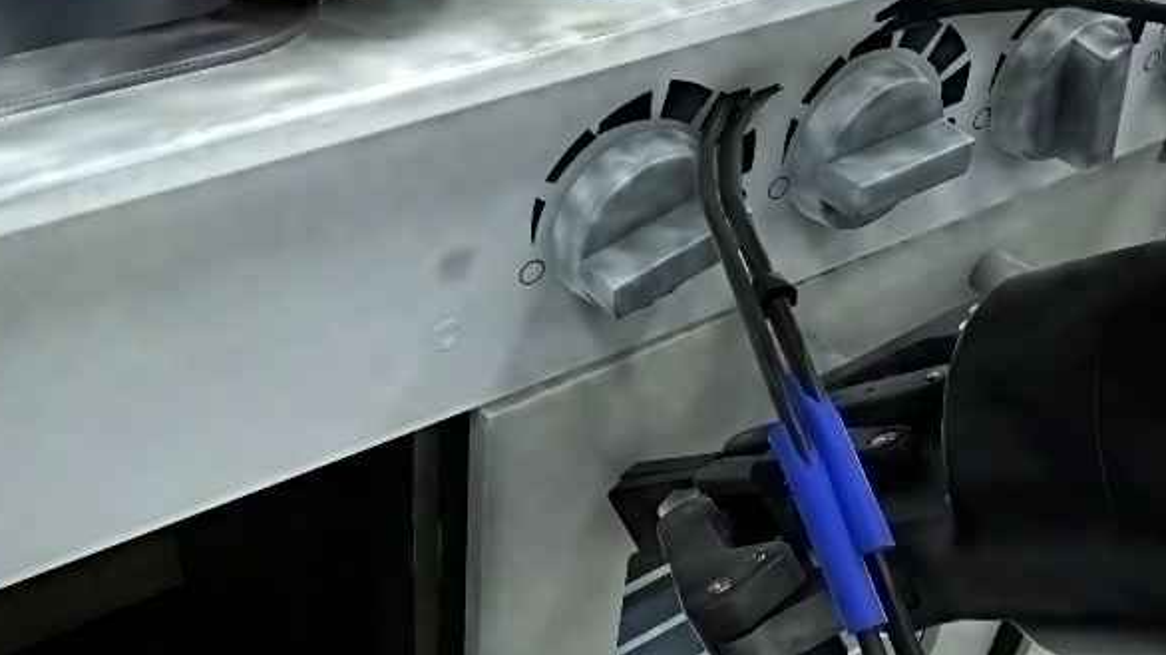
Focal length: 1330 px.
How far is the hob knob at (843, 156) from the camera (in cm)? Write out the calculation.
Real size ≈ 4.4 cm
Edge pixels: (790, 185), (942, 104)
Apparent size = sqrt((942 - 790)^2 + (185 - 104)^2) = 172 px
Depth = focal length * real size / apparent size = 1330 * 4.4 / 172 = 34.0 cm
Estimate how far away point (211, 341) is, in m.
0.254
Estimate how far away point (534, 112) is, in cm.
26.6
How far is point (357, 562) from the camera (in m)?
0.414
